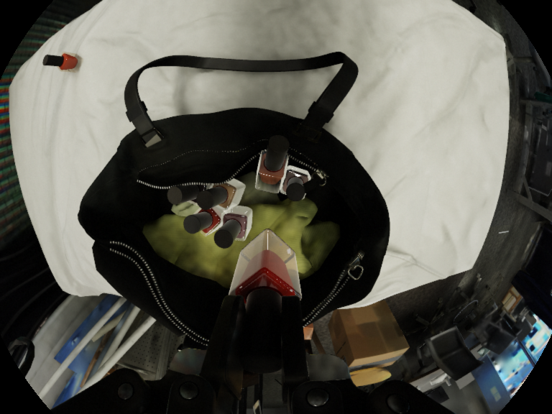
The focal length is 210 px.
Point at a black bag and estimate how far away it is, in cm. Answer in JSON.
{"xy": [154, 277], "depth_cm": 14.8}
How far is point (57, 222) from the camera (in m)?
0.30
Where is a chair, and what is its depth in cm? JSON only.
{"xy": [453, 361], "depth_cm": 87.1}
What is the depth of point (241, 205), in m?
0.25
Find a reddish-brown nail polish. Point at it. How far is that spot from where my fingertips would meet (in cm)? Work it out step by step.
Where the fingertips would meet: at (263, 311), depth ~ 7.9 cm
Reddish-brown nail polish: at (263, 175), depth ~ 18.9 cm
Ahead = object depth - fingertip depth = 18.9 - 7.9 = 11.0 cm
Right of the fingertips ~ -0.6 cm
Down from the fingertips ~ -7.2 cm
Distance = sqrt(ahead**2 + right**2 + down**2) = sqrt(11.0**2 + (-0.6)**2 + (-7.2)**2) = 13.2 cm
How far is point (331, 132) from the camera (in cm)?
25.2
